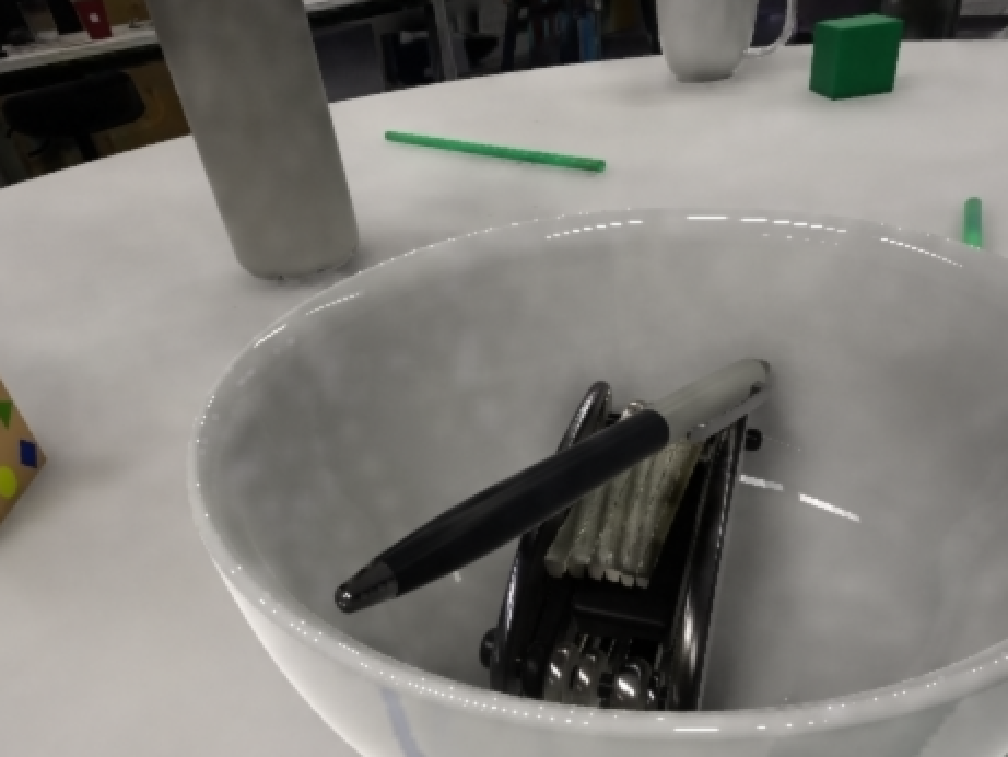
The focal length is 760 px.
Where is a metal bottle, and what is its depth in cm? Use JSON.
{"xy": [215, 57], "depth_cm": 34.2}
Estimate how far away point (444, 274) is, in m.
0.184
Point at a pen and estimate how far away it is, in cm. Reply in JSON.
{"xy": [587, 473], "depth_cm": 12.5}
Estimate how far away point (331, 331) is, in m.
0.164
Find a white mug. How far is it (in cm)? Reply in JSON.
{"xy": [709, 49], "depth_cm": 68.6}
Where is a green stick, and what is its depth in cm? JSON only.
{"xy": [558, 158], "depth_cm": 53.0}
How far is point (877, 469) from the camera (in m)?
0.175
